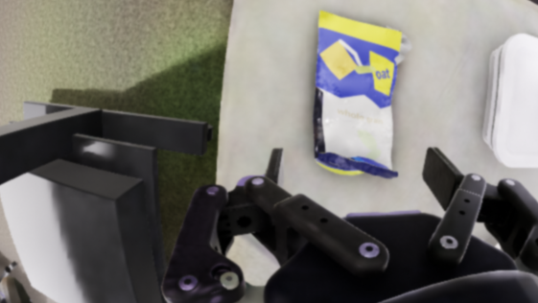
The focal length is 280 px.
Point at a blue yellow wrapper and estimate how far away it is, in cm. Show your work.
Position in the image: (347, 44)
Edge pixels: (351, 175), (366, 24)
Size in pixels = √((366 - 351)² + (175 - 24)²) = 152 px
Real size ≈ 10.8 cm
Distance = focal length · real size / size in pixels = 280 · 10.8 / 152 = 19.9 cm
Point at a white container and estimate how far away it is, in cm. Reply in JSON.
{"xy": [535, 91], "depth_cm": 16.4}
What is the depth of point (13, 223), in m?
0.39
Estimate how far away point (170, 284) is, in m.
0.06
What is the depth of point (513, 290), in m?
0.03
